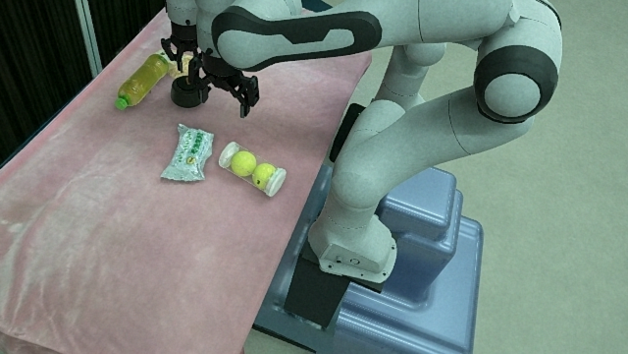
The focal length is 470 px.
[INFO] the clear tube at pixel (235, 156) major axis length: 0.15 m
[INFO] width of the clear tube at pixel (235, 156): 0.07 m
